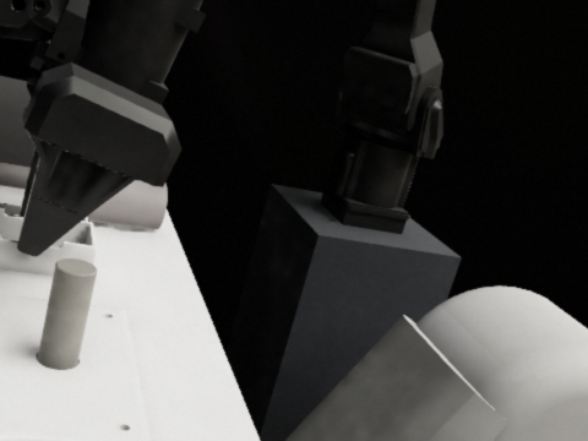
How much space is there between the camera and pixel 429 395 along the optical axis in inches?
18.94

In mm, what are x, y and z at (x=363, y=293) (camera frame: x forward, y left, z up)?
(675, -60, -63)

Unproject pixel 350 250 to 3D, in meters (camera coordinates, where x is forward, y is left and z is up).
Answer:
(0.656, -0.048, -0.025)

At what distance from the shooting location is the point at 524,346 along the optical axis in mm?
493

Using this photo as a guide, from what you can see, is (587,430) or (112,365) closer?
(112,365)

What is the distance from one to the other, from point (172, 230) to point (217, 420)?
0.746 feet

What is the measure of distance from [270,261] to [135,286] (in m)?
0.319

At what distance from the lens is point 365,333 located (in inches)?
27.19

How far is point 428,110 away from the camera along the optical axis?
25.61 inches

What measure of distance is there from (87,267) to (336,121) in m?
0.430

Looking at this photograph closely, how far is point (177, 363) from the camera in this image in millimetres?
355

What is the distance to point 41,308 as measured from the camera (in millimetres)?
352

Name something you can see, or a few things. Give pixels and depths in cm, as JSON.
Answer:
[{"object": "grey cylinder", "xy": [53, 343], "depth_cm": 30.4}]

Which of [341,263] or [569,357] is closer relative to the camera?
[569,357]

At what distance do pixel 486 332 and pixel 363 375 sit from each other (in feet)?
0.289

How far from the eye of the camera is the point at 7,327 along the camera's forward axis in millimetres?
327

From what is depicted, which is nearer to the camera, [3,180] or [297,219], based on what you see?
[3,180]

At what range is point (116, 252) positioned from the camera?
0.462 meters
